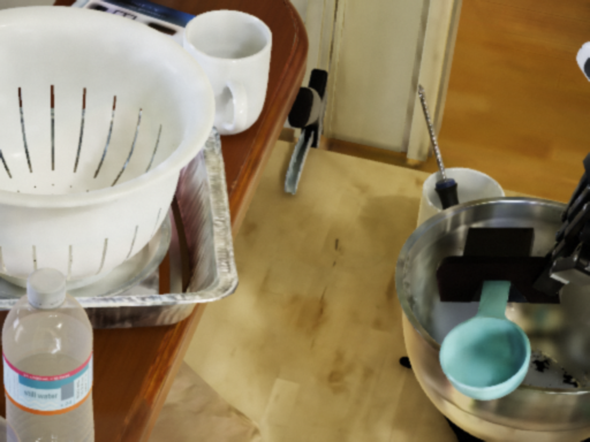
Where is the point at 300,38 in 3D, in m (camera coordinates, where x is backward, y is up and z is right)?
(-1.738, 0.191, 0.005)

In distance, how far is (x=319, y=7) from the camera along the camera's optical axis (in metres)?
3.154

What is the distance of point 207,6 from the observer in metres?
1.766

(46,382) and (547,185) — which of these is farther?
(547,185)

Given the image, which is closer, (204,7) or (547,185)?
(204,7)

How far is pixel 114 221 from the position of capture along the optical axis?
51.67 inches

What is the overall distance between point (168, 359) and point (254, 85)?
1.015ft

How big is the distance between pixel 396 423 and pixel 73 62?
17.56 inches

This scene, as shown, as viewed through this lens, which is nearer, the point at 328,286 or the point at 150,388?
the point at 150,388

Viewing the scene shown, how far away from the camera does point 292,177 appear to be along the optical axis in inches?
71.19

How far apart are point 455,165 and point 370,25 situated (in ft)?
1.169

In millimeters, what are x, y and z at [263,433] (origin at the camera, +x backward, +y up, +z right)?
(-1525, -195, -29)

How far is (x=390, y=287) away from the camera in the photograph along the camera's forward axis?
1.689m

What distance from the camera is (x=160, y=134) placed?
4.727 feet

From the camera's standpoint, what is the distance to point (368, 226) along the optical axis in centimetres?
175.9

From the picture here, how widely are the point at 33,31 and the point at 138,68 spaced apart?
0.315 feet

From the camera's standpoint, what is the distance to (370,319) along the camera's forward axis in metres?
1.651
